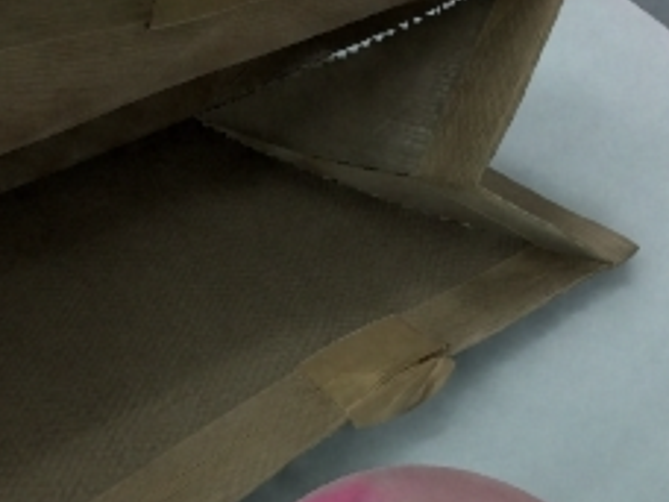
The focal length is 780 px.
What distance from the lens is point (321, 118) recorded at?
28.2 centimetres

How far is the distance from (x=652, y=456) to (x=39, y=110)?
8.05 inches

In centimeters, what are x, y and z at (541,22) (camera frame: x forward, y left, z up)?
(21.7, -5.9, 6.4)

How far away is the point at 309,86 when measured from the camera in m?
0.292

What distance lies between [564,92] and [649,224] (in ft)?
0.328

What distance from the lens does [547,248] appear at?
0.277 meters

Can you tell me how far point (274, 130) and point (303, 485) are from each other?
13.3 cm

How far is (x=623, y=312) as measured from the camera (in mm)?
271

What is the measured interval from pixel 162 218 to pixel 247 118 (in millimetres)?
51

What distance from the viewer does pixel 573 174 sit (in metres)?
0.329

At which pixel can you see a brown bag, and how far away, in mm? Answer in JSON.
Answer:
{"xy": [115, 327], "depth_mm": 267}

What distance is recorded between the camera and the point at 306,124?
28.7 cm

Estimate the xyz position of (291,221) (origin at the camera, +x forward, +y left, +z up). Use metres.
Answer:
(0.305, 0.015, 0.011)

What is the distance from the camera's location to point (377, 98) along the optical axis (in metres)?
0.264

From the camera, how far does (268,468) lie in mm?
211
